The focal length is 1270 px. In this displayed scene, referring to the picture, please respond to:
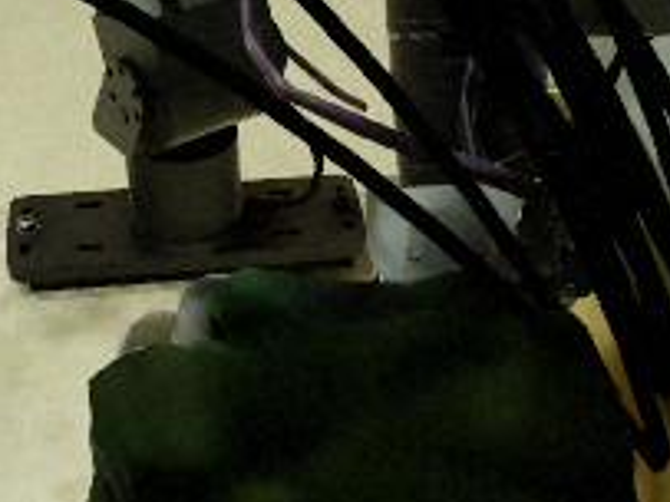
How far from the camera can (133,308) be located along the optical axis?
2.309 ft

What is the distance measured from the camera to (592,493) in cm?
18.0

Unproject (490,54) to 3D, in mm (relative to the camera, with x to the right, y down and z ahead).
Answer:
(22, -28, 185)

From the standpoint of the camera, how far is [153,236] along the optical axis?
70.9 cm

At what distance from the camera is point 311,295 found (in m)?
0.214

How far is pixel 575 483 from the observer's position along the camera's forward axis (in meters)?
0.178

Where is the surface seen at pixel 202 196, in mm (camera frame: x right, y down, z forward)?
(-70, -28, 693)

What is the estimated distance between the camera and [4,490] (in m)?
0.598

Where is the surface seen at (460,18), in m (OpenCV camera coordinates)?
(0.018, -0.033, 0.183)

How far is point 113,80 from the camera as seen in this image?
2.116 ft

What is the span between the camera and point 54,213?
2.429 feet

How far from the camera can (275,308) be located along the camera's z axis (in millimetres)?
211
